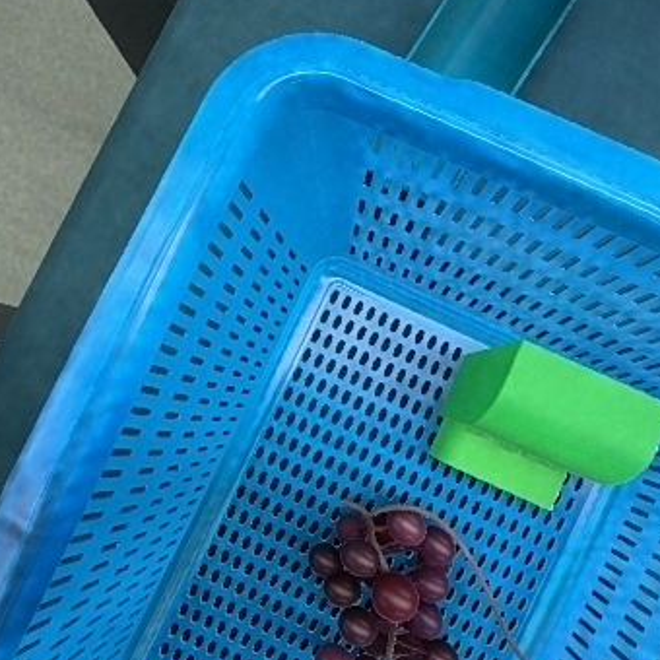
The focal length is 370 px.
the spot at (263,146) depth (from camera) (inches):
5
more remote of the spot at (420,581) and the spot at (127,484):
spot at (420,581)
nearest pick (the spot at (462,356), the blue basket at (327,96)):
blue basket at (327,96)
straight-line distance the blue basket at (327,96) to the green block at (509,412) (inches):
5
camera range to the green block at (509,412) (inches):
5
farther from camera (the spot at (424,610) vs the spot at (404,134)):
spot at (424,610)
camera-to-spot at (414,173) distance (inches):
5
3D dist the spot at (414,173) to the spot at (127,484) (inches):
6
